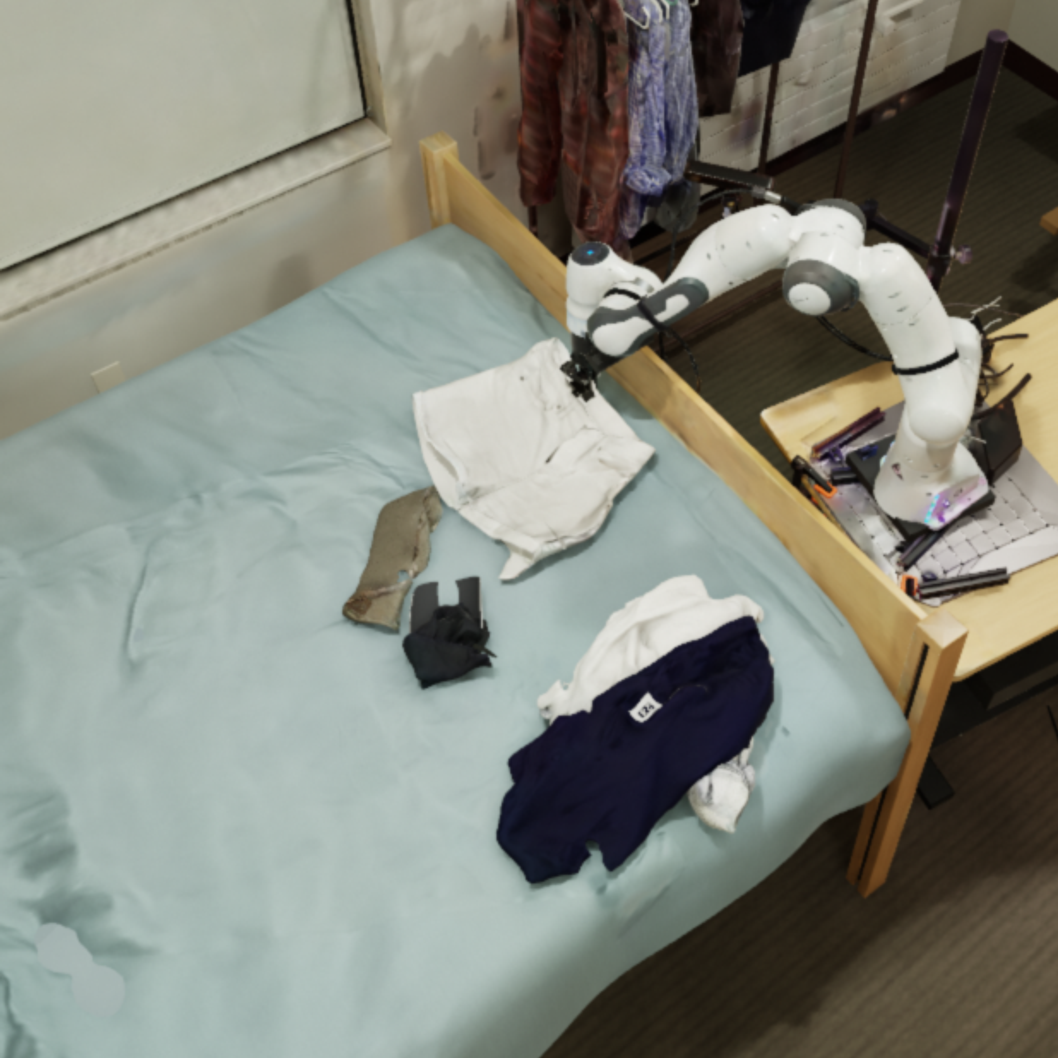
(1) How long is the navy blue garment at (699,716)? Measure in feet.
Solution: About 1.8 feet.
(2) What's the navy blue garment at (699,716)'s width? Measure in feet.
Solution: About 0.7 feet.
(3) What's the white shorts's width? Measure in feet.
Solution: About 1.2 feet.
